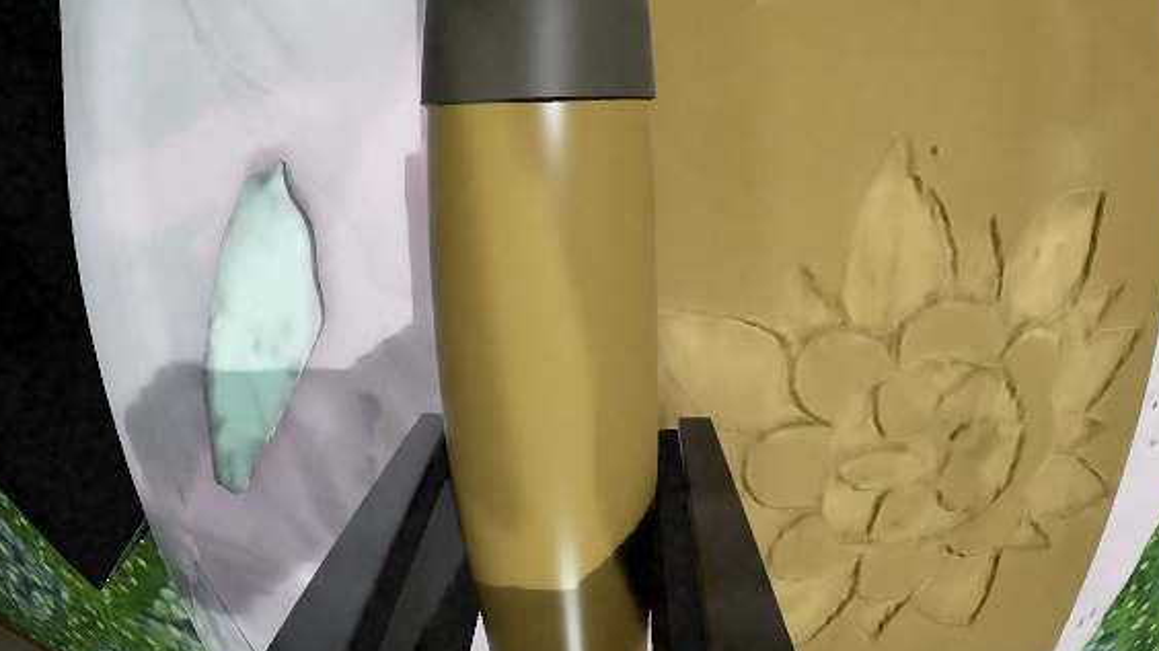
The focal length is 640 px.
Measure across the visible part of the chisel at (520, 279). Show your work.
Physical size ≈ 2.0 cm
Edges: (429, 281), (657, 278)
Size in the image = √((657 − 429)² + (281 − 278)²) = 228 px
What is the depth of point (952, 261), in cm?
15.1
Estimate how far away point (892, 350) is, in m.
0.158
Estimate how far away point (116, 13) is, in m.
0.146
